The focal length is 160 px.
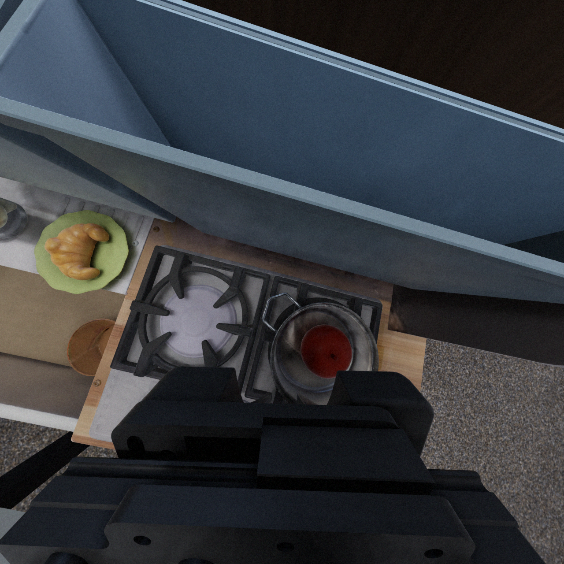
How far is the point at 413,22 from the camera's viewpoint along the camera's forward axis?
0.400 feet

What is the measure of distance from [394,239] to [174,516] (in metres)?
0.084

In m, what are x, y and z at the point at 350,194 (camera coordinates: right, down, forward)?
(0.043, -0.056, 0.104)

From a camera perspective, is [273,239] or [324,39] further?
[324,39]

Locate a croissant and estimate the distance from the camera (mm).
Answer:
[76, 263], 178 mm

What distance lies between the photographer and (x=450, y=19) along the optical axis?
0.117 meters

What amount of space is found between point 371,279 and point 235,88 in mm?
224

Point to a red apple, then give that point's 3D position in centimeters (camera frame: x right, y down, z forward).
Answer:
[321, 356], at (3.3, 6.2, 13.7)

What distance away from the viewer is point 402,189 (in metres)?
0.092

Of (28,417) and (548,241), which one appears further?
(28,417)

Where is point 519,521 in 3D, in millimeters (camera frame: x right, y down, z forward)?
(1025, 1032, 711)

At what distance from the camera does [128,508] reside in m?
0.023

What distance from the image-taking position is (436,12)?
0.116m

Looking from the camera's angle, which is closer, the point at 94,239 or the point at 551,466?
the point at 94,239

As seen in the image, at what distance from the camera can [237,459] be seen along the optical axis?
3.8 centimetres

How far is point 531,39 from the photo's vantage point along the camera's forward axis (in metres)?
0.117

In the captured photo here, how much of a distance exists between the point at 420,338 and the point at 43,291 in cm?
59.5

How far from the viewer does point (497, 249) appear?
4.9 centimetres

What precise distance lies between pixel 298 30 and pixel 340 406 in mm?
259
